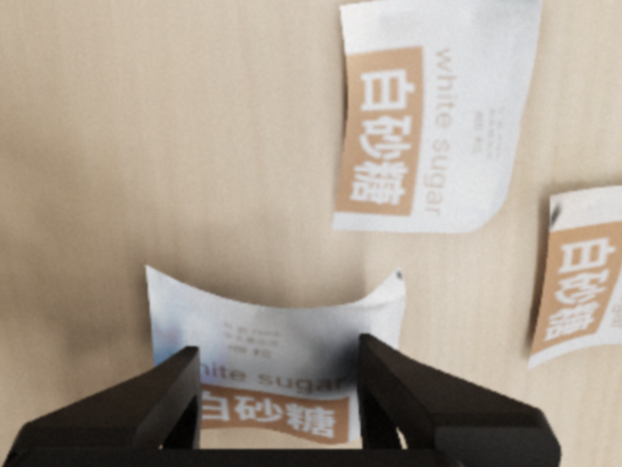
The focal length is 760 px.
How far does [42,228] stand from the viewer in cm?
19.7

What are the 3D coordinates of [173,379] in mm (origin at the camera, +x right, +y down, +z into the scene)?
(-28, 29, 152)

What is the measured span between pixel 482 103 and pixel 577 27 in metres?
0.03

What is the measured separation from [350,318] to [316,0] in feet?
0.25

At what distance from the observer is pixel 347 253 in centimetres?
21.1

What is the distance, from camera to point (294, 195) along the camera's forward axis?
0.20 metres

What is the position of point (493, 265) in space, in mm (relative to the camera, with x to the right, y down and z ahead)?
(51, 9, 218)

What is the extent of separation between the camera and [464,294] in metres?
0.22

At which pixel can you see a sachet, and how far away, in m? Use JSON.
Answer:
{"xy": [298, 384], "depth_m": 0.190}

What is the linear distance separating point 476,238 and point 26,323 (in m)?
0.13

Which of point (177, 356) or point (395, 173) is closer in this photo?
point (177, 356)

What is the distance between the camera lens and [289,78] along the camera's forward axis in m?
0.19

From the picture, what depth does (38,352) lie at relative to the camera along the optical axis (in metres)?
0.21

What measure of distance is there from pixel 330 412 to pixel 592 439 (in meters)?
0.10

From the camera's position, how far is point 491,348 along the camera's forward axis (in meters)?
0.23

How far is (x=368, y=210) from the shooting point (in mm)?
202
